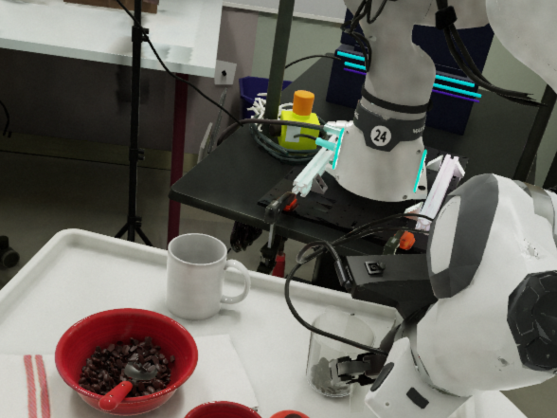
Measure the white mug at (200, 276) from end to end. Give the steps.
True size: about 11.5 cm
Opposite edges: (166, 275), (250, 279)
Size in pixels = sqrt((250 - 166)^2 + (279 - 275)^2) = 84 px
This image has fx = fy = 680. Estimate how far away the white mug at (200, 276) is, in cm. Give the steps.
Depth = focal length * true size / size in pixels = 680 * 11.5 / 84 = 93.1 cm
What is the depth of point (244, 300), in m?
1.018
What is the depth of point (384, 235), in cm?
111.3
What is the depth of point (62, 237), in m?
1.041
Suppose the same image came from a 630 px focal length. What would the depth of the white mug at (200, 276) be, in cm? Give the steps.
Depth = focal length * true size / size in pixels = 630 * 11.5 / 84 = 86.2 cm
